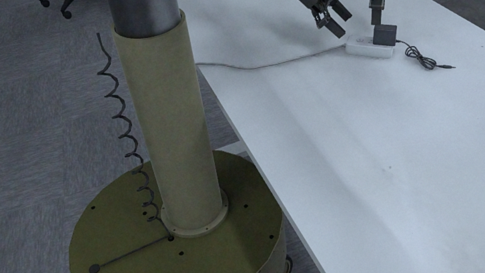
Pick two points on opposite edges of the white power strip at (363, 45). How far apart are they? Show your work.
Physical size ≈ 13.1 cm
Edge pixels: (343, 43), (392, 49)
Size in the image = √((392 − 343)² + (49 − 43)²) = 49 px
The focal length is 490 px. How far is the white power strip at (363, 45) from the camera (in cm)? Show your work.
Depth = focal length × physical size / size in the image = 490 × 13.1 / 49 = 131.0 cm
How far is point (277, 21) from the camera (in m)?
1.465
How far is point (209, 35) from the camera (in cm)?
143.0
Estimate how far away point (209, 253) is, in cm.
127.3
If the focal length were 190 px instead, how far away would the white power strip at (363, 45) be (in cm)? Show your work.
Depth = focal length × physical size / size in the image = 190 × 13.1 / 49 = 50.8 cm
